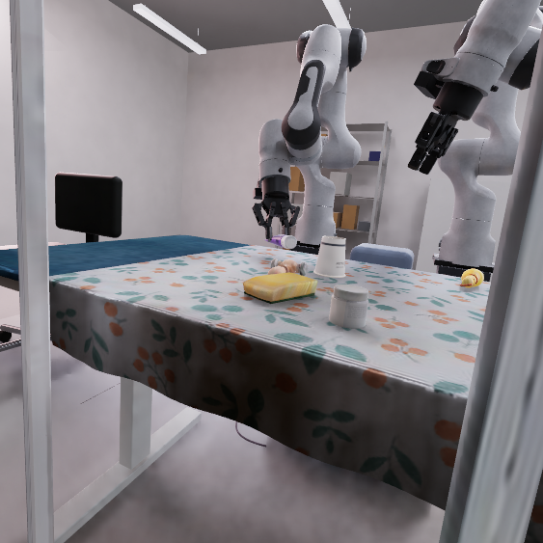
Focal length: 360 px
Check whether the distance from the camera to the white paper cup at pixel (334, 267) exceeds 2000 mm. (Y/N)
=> N
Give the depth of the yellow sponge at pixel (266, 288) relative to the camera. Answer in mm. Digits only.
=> 555
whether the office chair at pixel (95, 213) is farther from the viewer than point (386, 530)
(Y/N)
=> Y
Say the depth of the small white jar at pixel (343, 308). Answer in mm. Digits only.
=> 478
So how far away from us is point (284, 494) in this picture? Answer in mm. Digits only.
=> 1045
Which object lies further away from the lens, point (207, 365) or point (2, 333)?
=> point (2, 333)
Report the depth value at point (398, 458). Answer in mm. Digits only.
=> 376
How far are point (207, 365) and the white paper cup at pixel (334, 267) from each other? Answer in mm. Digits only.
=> 426
